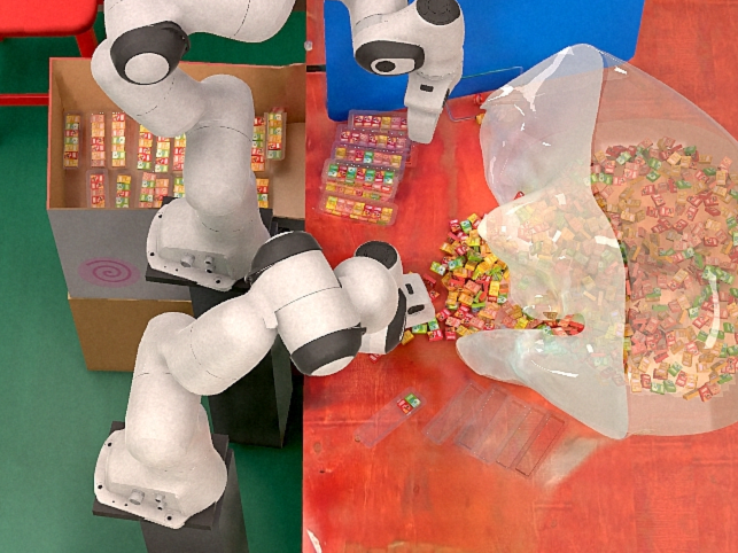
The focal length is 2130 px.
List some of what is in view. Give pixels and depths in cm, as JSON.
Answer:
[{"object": "plastic bag", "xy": [724, 296], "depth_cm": 366.4}, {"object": "tray", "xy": [540, 412], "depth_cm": 368.0}]

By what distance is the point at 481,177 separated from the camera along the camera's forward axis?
3927 millimetres

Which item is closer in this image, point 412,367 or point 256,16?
point 256,16

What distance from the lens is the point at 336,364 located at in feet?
10.15

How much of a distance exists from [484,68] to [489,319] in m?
0.50

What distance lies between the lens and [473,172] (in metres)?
3.93

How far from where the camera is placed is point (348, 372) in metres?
3.73

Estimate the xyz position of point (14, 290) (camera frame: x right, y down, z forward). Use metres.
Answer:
(-0.766, 0.031, 4.603)

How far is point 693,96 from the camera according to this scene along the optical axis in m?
4.01

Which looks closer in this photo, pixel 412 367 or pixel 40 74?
pixel 412 367

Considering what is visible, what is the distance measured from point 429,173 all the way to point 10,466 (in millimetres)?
1131

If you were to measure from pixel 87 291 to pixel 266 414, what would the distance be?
0.43m

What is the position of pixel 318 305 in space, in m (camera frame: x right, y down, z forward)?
(-0.073, 0.042, 3.083)

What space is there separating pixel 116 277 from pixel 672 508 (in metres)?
1.22

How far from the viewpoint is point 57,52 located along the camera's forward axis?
4.92 metres

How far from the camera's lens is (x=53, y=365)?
14.803 ft

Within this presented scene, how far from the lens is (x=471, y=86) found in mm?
3985

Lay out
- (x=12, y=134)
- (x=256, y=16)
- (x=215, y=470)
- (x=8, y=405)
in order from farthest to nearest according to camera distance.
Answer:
1. (x=12, y=134)
2. (x=8, y=405)
3. (x=215, y=470)
4. (x=256, y=16)
